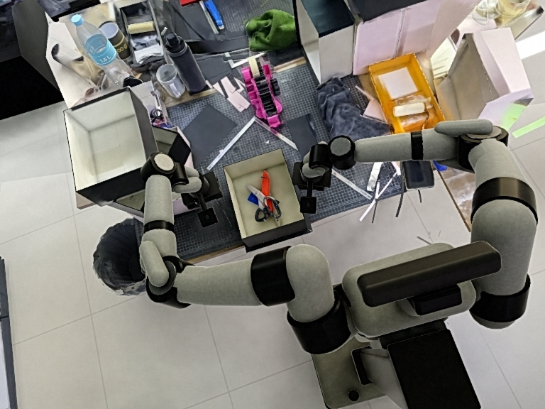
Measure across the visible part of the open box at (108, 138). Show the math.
True size: about 29.2 cm
Endpoints: (98, 97), (123, 198)
Apparent size = sqrt((123 - 98)^2 + (198 - 97)^2) = 104 px
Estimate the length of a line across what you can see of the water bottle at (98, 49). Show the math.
True size: about 8.3 cm
Endpoints: (90, 56), (109, 41)
Apparent size = sqrt((109 - 90)^2 + (56 - 41)^2) = 24 px
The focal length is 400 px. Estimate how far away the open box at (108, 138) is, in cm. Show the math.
Distance = focal length * true size / apparent size = 400 * 29.2 / 104 = 112.3 cm
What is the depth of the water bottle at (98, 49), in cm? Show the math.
Distance = focal length * true size / apparent size = 400 * 8.3 / 24 = 138.3 cm
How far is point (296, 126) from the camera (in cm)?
136.7
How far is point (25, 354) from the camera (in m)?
2.026
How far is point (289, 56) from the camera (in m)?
1.474
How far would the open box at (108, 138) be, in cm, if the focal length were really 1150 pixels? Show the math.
Distance = focal length * true size / apparent size = 1150 * 29.2 / 104 = 322.9 cm
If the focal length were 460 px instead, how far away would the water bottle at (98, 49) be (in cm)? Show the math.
Distance = focal length * true size / apparent size = 460 * 8.3 / 24 = 159.1 cm
